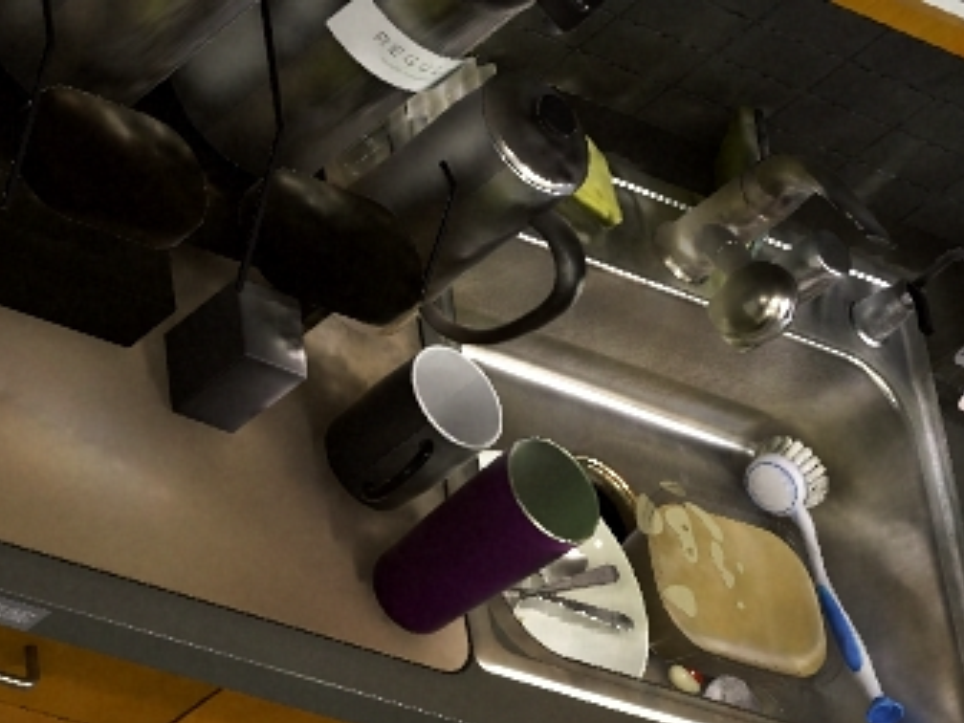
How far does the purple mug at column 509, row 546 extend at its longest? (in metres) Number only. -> 0.17
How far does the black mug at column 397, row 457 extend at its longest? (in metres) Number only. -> 0.13
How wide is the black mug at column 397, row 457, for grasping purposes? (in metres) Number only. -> 0.08
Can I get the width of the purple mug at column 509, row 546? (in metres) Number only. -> 0.07
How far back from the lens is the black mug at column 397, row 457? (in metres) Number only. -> 3.79
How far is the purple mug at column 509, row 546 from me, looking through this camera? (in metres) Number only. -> 3.72
